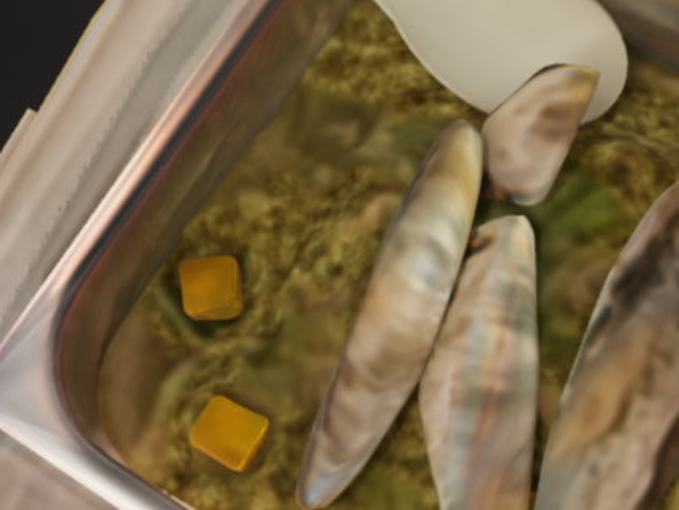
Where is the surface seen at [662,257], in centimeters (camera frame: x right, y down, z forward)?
(10.3, 0.1, 79.2)

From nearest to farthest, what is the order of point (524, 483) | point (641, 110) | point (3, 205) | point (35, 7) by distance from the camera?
point (524, 483) → point (641, 110) → point (3, 205) → point (35, 7)

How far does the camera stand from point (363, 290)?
83.3cm

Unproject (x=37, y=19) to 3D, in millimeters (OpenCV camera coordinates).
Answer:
(-170, -132, 1400)

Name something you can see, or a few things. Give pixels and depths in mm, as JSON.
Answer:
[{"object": "grey fish", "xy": [652, 382], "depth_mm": 787}]

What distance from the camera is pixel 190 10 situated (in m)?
0.964

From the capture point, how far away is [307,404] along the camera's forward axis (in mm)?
848

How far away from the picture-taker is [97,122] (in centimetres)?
94.5

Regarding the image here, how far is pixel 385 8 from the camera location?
0.850 metres

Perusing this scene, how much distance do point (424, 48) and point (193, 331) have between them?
0.130m

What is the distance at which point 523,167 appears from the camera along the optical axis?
802mm

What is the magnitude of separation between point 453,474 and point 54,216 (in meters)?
0.225

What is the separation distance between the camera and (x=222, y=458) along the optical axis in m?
0.834

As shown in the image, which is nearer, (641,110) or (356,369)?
(356,369)

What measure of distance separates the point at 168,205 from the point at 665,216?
173 mm

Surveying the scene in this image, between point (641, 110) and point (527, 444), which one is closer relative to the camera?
point (527, 444)

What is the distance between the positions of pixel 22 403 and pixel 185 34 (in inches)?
8.02

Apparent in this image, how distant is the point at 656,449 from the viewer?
2.586 ft
